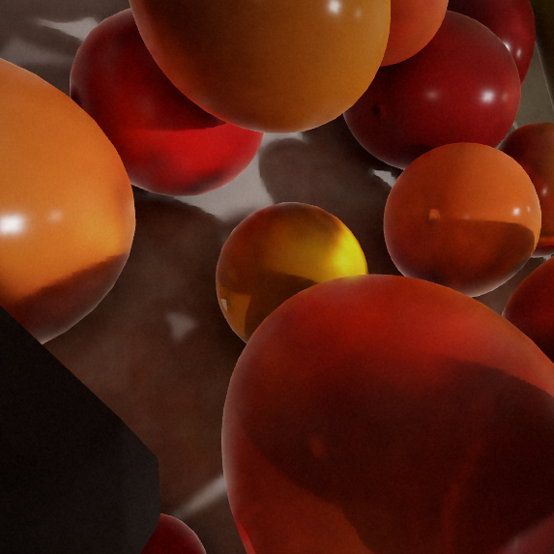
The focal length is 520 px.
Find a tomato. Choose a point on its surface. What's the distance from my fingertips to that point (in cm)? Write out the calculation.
Where the fingertips would meet: pixel (372, 486), depth ≈ 9.1 cm
Tomato: pixel (445, 205), depth ≈ 18.5 cm
Forward = object depth − fingertip depth = 18.5 − 9.1 = 9.4 cm
Right of the fingertips ≈ 2.9 cm
Down from the fingertips ≈ -5.8 cm
Straight-line distance = √(forward² + right² + down²) = √(9.4² + 2.9² + (-5.8)²) = 11.4 cm
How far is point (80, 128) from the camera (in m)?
0.116
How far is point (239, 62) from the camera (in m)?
0.105
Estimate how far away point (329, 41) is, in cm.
10.7
